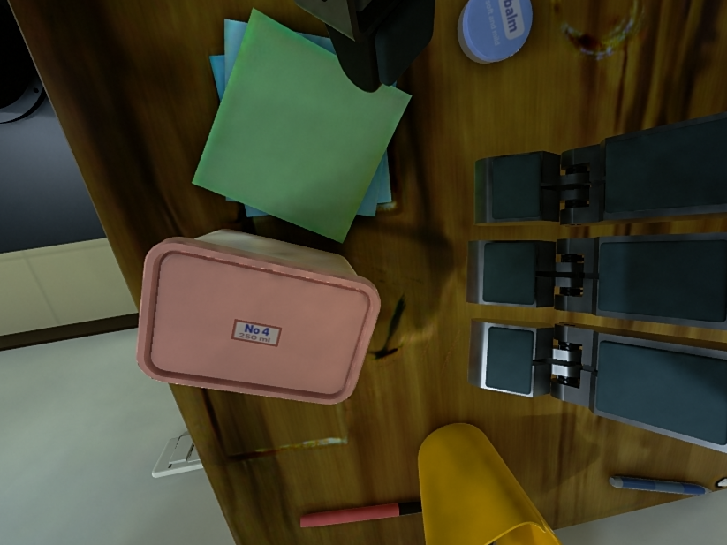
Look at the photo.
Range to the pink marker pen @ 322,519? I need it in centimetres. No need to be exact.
32cm
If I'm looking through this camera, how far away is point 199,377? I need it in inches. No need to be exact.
7in
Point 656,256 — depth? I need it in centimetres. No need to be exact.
10cm
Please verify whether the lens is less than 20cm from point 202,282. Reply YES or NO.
YES
